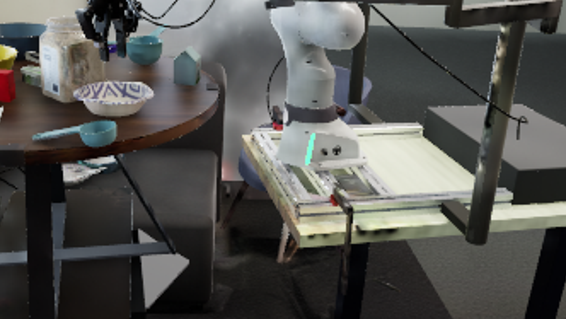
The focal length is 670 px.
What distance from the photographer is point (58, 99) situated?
1.314m

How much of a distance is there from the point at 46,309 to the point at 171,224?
1033mm

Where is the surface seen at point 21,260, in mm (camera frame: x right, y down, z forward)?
(-612, 235, 1549)

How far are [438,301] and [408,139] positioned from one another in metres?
1.019

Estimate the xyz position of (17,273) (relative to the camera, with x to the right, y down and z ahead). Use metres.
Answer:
(-0.605, 0.261, 1.511)

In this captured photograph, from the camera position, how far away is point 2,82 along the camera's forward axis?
1281 millimetres

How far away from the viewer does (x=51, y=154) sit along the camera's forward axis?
3.577ft

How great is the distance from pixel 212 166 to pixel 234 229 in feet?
1.539

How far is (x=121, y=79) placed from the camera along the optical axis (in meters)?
1.494

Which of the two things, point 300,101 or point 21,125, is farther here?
point 300,101

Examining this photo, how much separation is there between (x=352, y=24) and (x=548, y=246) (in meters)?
1.020

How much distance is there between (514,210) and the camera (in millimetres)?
1552

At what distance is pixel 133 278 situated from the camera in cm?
153.8

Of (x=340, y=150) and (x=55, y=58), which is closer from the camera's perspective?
(x=55, y=58)

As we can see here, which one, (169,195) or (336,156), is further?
(169,195)

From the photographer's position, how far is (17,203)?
183.2cm

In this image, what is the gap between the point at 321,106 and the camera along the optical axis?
156.3 centimetres
